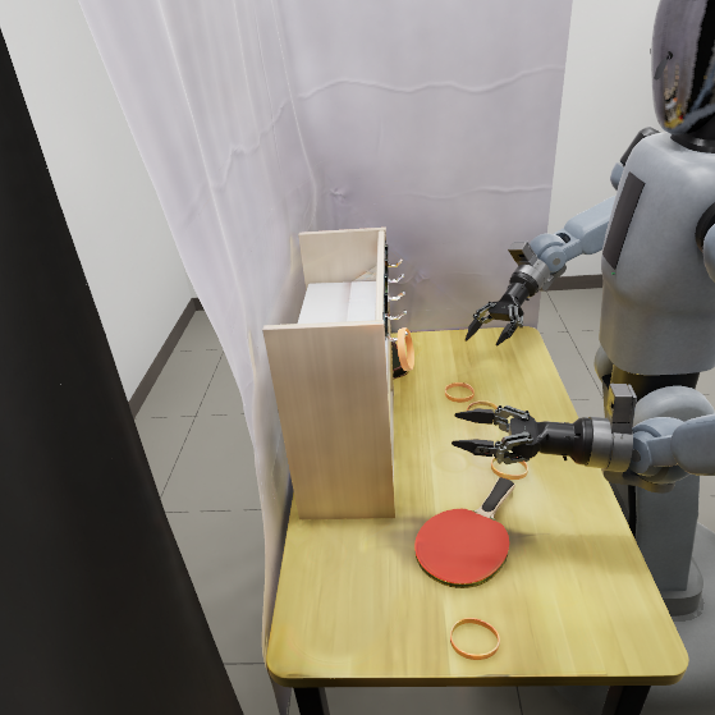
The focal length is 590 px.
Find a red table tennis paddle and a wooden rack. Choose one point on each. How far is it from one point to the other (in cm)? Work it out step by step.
Red table tennis paddle: at (459, 559), depth ≈ 97.8 cm
Wooden rack: at (330, 416), depth ≈ 95.4 cm
Gap across the image ≈ 31.8 cm
Depth gap = 97.8 − 95.4 = 2.4 cm
Total distance = √(gap across the image² + depth gap²) = √(31.8² + 2.4²) = 31.9 cm
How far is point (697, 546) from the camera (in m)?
1.556
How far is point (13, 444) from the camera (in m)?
0.346
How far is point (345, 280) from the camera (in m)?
1.238
